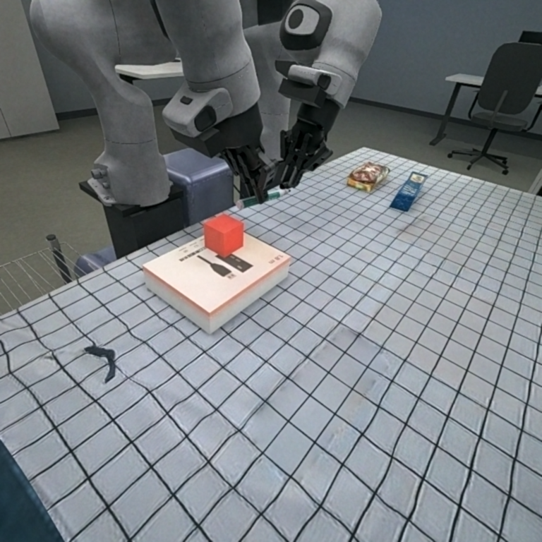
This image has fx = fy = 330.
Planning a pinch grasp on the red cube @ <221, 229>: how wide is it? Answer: The breadth of the red cube @ <221, 229> is about 6.9 cm.
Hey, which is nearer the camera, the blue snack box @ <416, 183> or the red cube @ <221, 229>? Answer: When the blue snack box @ <416, 183> and the red cube @ <221, 229> are compared by distance to the camera, the closer is the red cube.
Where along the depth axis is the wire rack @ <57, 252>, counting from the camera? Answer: The depth of the wire rack @ <57, 252> is 91.2 cm.
